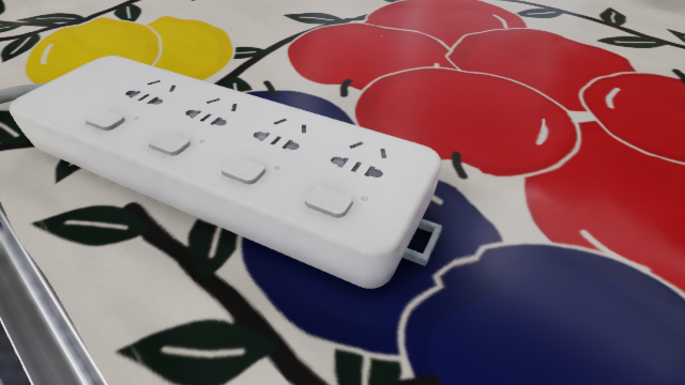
distance camera to point <625, 176> (millimetres) ... 225
depth order the white power strip seen at <232, 176> vs point <596, 145> - farther ... point <596, 145>
straight-line distance point <222, 32> to the white power strip seen at <232, 176> (millimetres) ... 224
viewer distance to point <424, 353> (millimetres) ... 156
point <534, 373> distance from viewpoint (millimetres) ... 151
point <472, 378> vs point <222, 32> nearer ... point <472, 378>
depth reading for point <413, 43> (millimetres) ... 345
